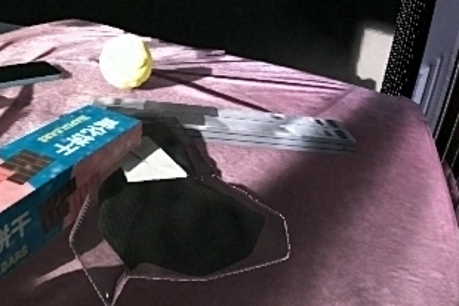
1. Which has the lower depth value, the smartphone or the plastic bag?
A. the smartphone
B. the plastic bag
B
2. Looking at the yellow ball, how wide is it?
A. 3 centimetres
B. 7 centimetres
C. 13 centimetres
B
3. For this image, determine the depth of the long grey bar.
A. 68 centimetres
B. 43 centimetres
B
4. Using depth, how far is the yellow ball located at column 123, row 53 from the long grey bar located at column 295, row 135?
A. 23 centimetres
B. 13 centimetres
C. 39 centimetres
A
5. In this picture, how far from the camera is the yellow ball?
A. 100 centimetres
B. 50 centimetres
B
